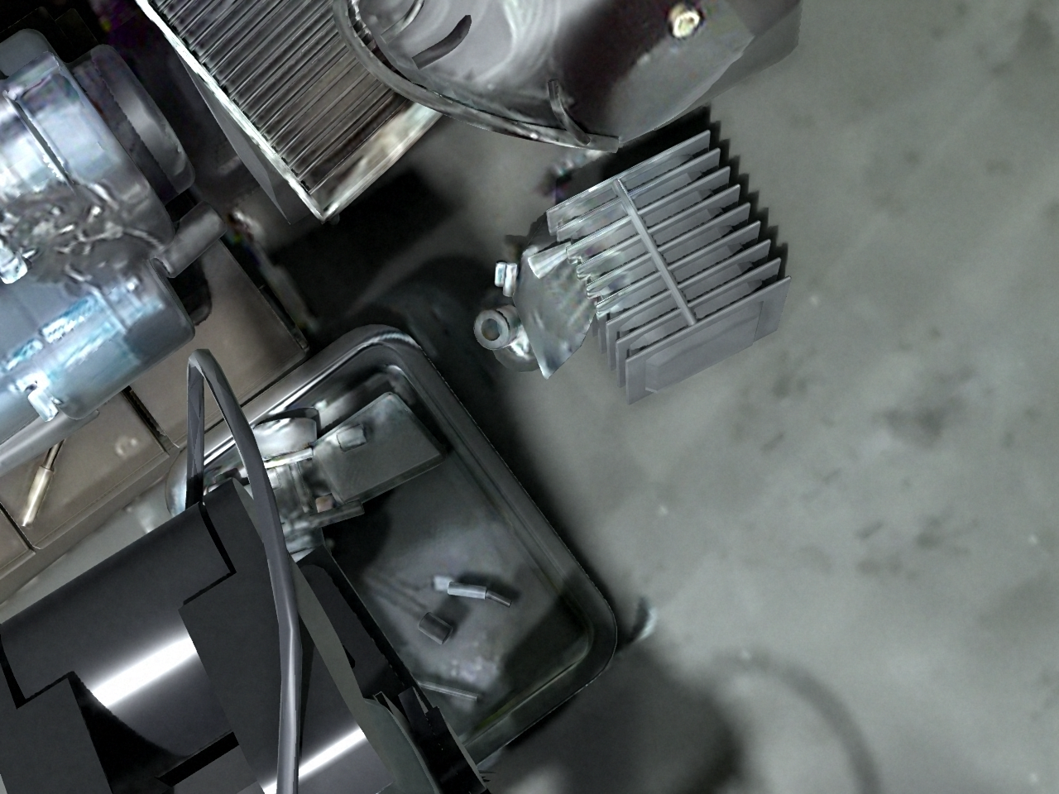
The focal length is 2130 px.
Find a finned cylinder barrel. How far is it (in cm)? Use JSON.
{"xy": [686, 251], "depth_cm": 124.9}
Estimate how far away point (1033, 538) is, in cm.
132.3
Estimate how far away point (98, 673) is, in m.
0.59
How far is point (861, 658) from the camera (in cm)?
131.4
